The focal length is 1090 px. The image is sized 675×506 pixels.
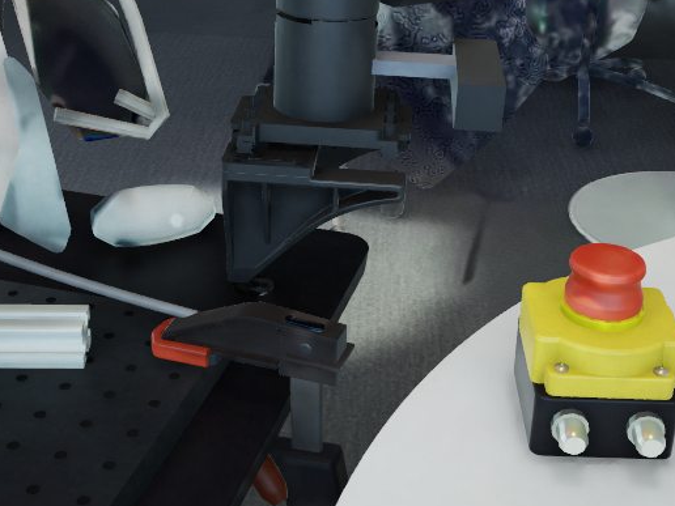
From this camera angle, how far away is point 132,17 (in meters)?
0.649

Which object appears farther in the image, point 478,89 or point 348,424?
point 348,424

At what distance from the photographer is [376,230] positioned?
2658 mm

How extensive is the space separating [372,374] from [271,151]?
4.992 feet

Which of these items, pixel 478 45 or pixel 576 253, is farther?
pixel 478 45

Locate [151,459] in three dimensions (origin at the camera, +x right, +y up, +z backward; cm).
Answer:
(-8.8, -9.8, -51.4)

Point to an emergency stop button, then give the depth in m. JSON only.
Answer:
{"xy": [589, 405], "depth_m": 0.518}

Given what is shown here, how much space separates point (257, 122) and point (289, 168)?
33 millimetres

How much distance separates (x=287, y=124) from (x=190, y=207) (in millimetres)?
148

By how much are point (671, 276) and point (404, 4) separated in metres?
0.250

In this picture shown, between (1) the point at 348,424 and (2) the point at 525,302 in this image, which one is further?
(1) the point at 348,424

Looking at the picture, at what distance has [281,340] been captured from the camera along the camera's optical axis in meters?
0.552

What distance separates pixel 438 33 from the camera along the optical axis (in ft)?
8.144

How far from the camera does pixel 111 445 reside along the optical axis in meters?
0.516

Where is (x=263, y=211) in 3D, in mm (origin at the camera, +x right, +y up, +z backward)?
(-41, 23, -604)

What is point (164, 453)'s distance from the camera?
526mm

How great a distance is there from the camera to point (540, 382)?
52.7 centimetres

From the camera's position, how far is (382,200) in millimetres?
586
